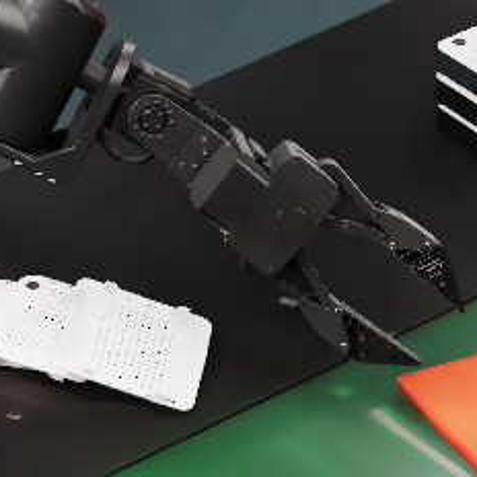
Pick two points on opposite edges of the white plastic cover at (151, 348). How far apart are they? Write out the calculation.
Real size: about 10.2 cm
Edges: (66, 320), (203, 366)
Size in the image = sqrt((203 - 66)^2 + (366 - 320)^2) = 145 px
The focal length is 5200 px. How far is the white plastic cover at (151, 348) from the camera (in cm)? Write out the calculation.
Depth = focal length * real size / size in the image = 5200 * 10.2 / 145 = 365.8 cm
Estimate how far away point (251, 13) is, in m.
5.55
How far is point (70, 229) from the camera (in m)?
3.83
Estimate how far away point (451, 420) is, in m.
3.62
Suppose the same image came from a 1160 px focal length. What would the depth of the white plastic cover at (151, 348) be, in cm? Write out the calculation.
Depth = focal length * real size / size in the image = 1160 * 10.2 / 145 = 81.6 cm
